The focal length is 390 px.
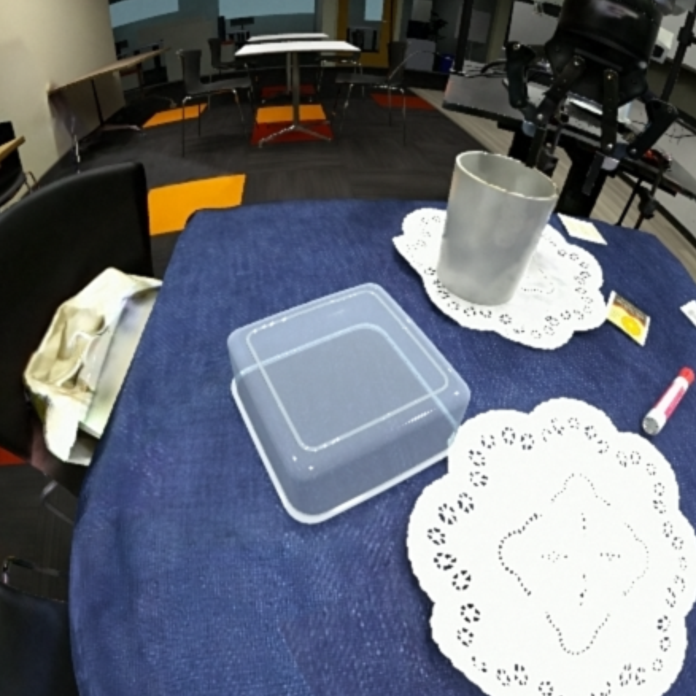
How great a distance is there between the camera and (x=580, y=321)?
348mm

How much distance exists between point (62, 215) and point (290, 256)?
0.40 m

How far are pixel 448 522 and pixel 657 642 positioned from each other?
190mm

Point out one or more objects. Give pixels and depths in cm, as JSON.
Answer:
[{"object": "clear plastic container", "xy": [344, 356], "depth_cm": 23.5}, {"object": "chair", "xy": [23, 280], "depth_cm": 44.0}, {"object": "mug", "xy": [522, 205], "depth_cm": 27.1}, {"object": "printed tea packet", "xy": [638, 326], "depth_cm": 36.0}]

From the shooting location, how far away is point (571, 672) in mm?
152

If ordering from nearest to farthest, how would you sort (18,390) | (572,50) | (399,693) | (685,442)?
1. (399,693)
2. (572,50)
3. (685,442)
4. (18,390)

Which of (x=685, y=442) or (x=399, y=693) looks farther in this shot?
(x=685, y=442)

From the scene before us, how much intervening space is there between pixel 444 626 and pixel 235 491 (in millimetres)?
152

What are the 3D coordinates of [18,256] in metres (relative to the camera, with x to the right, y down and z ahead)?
(-0.474, -0.155, 0.426)

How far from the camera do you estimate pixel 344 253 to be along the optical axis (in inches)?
16.12

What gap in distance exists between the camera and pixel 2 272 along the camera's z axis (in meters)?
0.40

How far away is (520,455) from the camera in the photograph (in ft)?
0.84

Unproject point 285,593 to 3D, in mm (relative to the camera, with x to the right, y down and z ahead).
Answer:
(-37, 140, 194)

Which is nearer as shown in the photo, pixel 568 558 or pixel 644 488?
pixel 568 558

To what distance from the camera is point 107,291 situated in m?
0.53

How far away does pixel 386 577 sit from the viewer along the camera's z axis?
202mm

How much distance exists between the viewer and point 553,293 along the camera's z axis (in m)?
0.38

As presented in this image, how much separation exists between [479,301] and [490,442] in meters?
0.14
